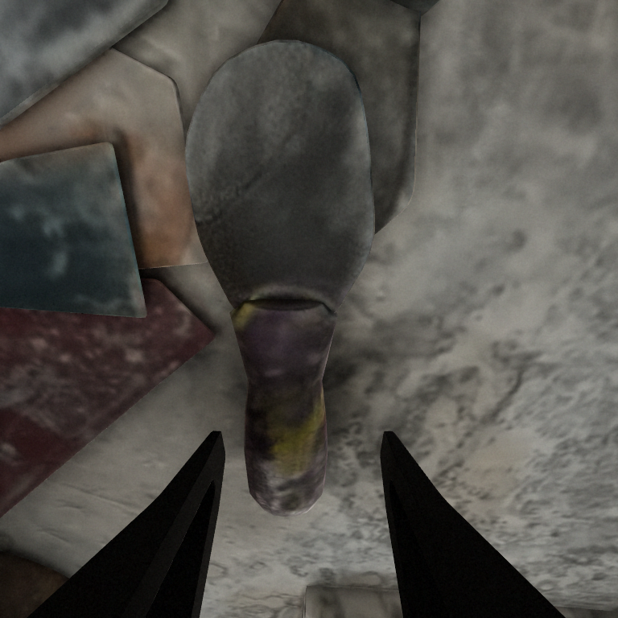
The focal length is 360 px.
TCP to the purple handled scraper at (274,228) along tool axis: 21 millimeters.
the point at (47,579) forward separation from the fingertips along the approach axis: 9 millimeters.
depth reading for the point at (6,475): 157 millimeters.
fingertip-to-point at (430,70) distance: 121 millimeters.
